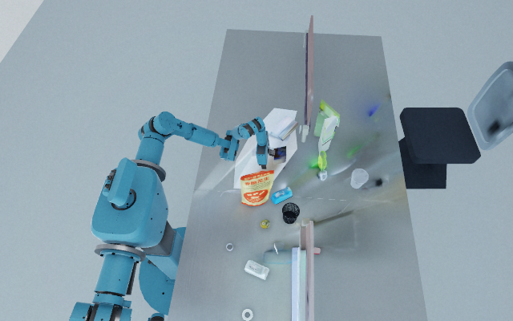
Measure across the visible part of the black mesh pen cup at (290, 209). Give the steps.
Physical size ≈ 11.3 cm
Opposite edges: (290, 202), (290, 223)
Size in pixels = 223 - 202 = 21 px
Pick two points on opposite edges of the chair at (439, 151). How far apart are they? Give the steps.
Physical size ≈ 65.7 cm
Opposite edges: (439, 107), (439, 188)
Size in pixels = 188 - 107 = 81 px
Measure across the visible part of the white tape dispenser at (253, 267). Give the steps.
Physical size ≈ 11.4 cm
Opposite edges: (246, 264), (267, 274)
Size in pixels = √((267 - 246)² + (274 - 264)²) = 23 px
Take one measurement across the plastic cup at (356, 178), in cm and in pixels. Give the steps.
Physical size ≈ 11.2 cm
Opposite edges: (351, 184), (365, 170)
Size in pixels = √((365 - 351)² + (184 - 170)²) = 20 px
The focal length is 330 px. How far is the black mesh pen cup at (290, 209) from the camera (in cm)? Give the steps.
Depth = focal length · physical size / size in pixels = 330 · 11.3 / 21 = 177.6 cm
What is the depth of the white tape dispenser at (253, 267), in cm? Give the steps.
Depth = focal length · physical size / size in pixels = 330 · 11.4 / 23 = 163.6 cm
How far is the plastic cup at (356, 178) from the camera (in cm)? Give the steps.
Depth = focal length · physical size / size in pixels = 330 · 11.2 / 20 = 184.8 cm
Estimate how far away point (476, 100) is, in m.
2.38
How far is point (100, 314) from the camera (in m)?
1.05
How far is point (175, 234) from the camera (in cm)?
164.0
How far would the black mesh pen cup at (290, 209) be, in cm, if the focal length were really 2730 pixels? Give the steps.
Depth = focal length · physical size / size in pixels = 2730 · 11.3 / 21 = 1469.0 cm
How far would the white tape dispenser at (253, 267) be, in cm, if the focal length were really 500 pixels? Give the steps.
Depth = focal length · physical size / size in pixels = 500 · 11.4 / 23 = 247.8 cm
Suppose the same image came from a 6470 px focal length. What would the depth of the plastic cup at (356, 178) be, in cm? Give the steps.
Depth = focal length · physical size / size in pixels = 6470 · 11.2 / 20 = 3623.2 cm
